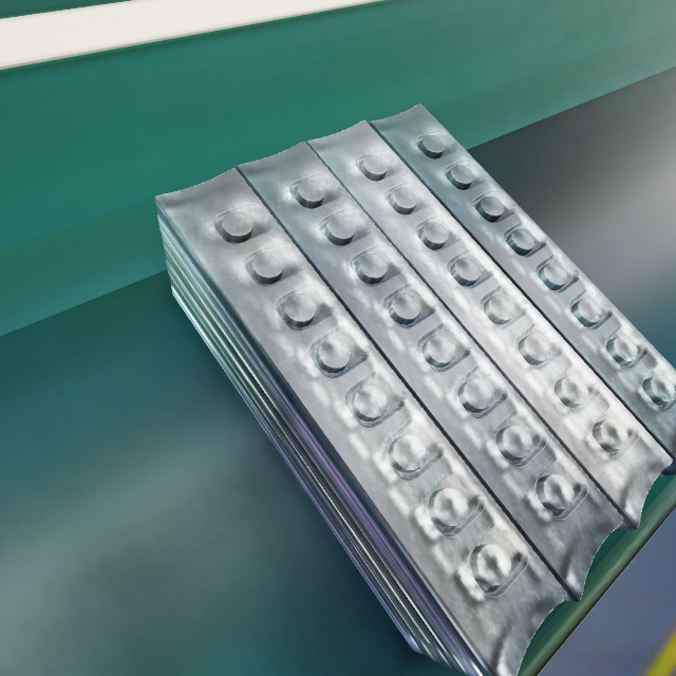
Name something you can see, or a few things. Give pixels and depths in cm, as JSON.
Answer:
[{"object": "filled plate", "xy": [420, 330], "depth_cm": 16.6}]

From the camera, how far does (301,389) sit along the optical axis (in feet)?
0.480

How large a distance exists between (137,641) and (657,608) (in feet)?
4.156

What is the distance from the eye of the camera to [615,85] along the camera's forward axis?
409 millimetres

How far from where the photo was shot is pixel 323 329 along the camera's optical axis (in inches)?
6.19

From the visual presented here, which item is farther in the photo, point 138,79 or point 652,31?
point 652,31

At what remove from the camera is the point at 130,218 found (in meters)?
0.240

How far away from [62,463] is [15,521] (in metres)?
0.025

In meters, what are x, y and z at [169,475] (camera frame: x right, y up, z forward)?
(-0.070, -0.058, 0.192)

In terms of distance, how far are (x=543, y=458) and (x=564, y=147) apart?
0.291 meters

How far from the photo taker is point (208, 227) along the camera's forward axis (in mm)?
164

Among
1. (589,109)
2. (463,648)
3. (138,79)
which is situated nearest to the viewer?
(463,648)

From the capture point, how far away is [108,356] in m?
0.207

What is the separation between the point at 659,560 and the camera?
107.8cm

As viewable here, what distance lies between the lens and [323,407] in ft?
0.477

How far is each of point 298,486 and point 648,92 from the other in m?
0.466

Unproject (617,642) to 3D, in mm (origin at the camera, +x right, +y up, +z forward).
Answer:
(593, -647, 976)

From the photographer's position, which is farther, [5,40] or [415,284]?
[5,40]
